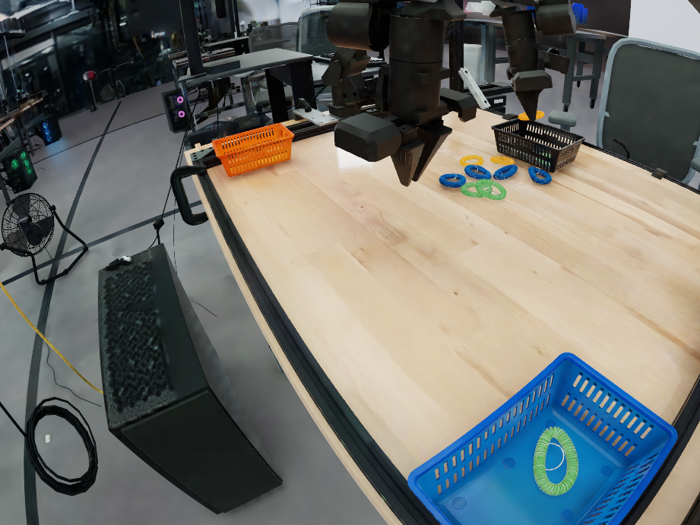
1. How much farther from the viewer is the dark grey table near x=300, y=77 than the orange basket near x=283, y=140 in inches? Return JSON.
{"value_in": 18.8}
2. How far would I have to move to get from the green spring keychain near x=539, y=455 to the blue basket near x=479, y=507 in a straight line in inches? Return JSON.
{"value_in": 2.3}
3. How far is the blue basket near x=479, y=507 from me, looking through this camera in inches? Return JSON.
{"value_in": 8.6}
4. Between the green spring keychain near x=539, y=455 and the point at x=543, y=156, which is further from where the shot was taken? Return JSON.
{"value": "point at x=543, y=156"}
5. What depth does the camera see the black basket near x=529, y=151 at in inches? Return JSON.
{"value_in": 23.8}
